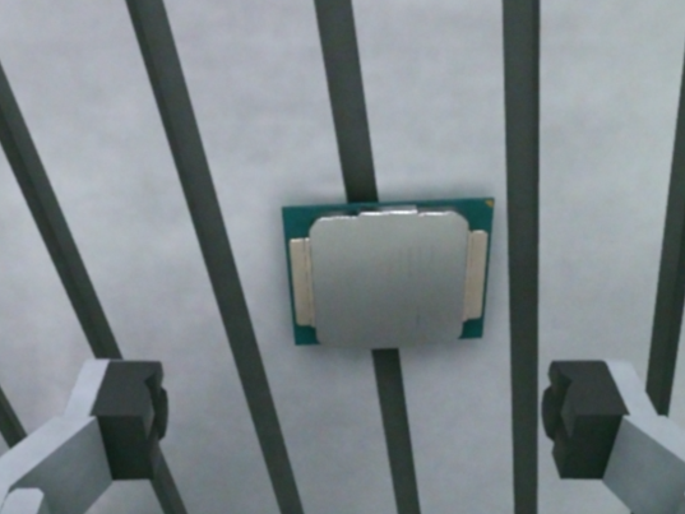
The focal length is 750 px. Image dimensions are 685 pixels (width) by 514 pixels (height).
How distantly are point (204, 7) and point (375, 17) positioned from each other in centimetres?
3.7

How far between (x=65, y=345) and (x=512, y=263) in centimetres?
13.0

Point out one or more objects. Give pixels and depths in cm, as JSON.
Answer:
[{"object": "cpu", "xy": [393, 286], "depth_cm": 19.7}]

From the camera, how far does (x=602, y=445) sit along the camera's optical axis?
0.139 meters

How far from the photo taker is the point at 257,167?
18.4 centimetres

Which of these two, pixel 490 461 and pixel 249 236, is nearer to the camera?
pixel 249 236

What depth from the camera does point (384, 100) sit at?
0.574 ft

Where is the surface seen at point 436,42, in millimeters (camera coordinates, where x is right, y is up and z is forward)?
(21, 48, 168)

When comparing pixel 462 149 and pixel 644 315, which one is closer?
pixel 462 149

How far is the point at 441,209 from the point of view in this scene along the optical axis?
0.187 metres

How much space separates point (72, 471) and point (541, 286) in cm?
13.1

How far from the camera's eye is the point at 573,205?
19.2 centimetres

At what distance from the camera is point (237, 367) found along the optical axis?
8.78 inches

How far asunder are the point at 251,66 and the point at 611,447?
110 mm

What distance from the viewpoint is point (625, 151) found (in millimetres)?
184

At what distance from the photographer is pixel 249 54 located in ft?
0.552

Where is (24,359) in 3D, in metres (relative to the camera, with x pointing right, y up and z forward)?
(-0.093, -0.030, 0.218)

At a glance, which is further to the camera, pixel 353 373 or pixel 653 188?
pixel 353 373
